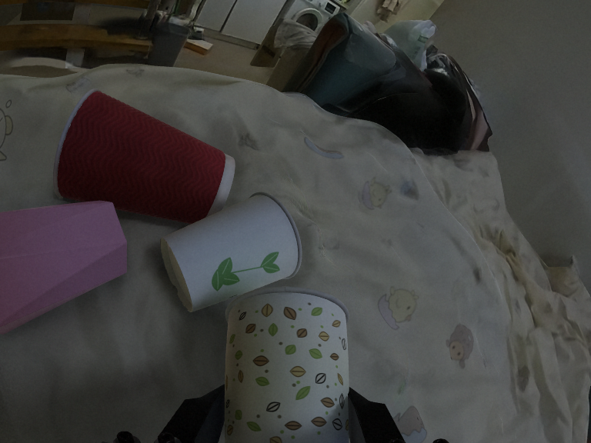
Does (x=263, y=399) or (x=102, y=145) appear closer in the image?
(x=263, y=399)

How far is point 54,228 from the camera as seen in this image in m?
0.107

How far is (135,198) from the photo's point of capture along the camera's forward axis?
0.173m

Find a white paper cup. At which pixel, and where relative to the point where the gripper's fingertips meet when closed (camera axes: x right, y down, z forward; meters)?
(246, 242), offset (-0.026, -0.071, 0.048)

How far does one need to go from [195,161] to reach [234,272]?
0.275 feet

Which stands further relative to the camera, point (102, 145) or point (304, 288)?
point (102, 145)

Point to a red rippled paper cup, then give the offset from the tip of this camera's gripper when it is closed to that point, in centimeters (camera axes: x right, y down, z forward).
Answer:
(175, 188), offset (-7.9, -10.8, 5.6)

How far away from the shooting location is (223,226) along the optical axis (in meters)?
0.172

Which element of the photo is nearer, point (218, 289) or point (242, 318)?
point (242, 318)

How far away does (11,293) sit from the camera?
8.1 centimetres

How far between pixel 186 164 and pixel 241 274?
8.5cm

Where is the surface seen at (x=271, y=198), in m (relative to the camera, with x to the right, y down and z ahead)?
(-0.017, -0.016, 0.198)

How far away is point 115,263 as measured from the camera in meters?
0.143

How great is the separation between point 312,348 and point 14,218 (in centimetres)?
16.6

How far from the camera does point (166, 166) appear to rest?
0.173 meters

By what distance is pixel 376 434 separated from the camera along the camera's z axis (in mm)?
70

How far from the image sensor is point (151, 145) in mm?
166

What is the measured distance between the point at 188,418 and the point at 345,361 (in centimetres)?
7.1

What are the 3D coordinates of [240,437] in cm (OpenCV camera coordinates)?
(-2.1, 8.2, 8.2)
